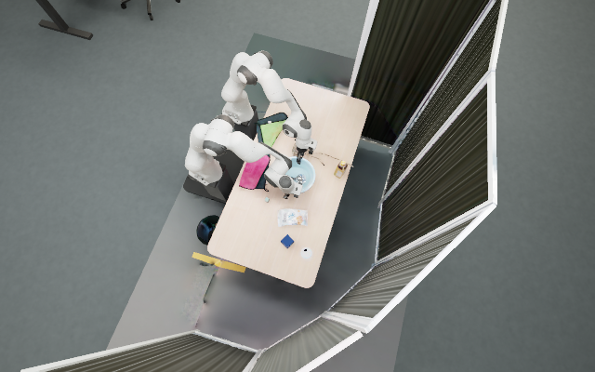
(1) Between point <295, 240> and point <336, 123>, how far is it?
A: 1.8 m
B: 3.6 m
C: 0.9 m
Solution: C: 0.9 m
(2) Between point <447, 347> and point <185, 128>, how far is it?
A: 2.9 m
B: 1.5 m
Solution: A: 2.9 m
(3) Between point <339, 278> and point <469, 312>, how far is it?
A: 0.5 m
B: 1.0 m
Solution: B: 1.0 m
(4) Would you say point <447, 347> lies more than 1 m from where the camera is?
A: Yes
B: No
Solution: A: Yes
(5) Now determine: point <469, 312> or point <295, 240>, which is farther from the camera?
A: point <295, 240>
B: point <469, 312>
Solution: B: point <469, 312>
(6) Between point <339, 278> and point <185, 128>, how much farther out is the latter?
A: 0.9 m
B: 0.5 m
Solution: B: 0.5 m
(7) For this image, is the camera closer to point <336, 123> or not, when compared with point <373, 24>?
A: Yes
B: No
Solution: B: No
